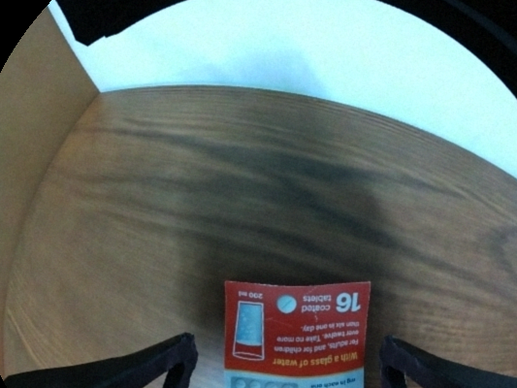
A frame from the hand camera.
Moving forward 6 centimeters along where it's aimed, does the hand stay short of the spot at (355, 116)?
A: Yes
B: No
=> A
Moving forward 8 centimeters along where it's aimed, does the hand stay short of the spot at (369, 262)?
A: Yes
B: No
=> B
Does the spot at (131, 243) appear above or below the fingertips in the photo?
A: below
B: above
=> B
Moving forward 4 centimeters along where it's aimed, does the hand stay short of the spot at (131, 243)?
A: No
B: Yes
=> B
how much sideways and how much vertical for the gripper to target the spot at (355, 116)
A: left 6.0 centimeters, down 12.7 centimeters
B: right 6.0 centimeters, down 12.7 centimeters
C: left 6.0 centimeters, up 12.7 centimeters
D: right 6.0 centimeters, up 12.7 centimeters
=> D
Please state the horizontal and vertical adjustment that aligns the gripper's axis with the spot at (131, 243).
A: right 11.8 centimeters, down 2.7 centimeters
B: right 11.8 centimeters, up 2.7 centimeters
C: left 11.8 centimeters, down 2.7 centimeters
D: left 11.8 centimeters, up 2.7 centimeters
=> D
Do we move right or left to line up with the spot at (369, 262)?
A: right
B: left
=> A
